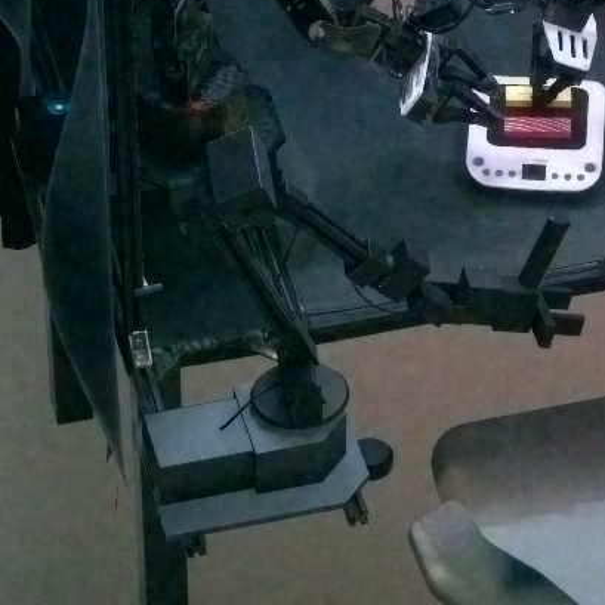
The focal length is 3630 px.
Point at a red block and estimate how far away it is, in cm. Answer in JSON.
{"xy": [561, 126], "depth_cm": 412.5}
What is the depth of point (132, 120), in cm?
364.9
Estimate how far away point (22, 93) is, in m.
4.115
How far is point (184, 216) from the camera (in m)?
3.509
